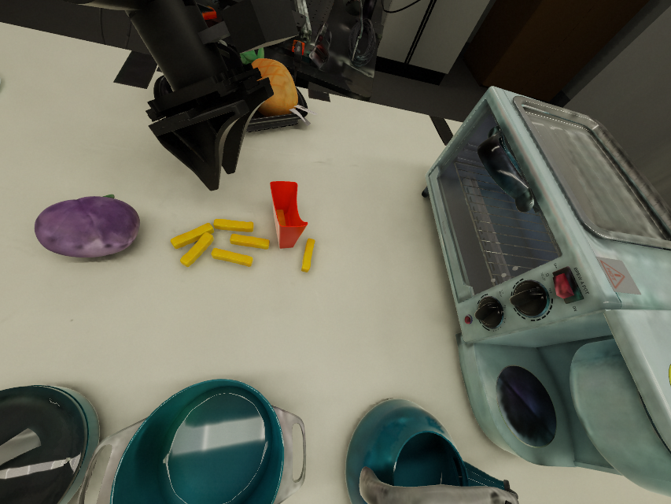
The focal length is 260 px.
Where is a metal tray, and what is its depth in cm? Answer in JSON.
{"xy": [630, 220], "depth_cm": 28.9}
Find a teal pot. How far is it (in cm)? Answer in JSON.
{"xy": [207, 435], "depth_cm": 25.6}
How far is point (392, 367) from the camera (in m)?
0.340
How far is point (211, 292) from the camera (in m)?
0.323
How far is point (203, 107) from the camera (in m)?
0.256
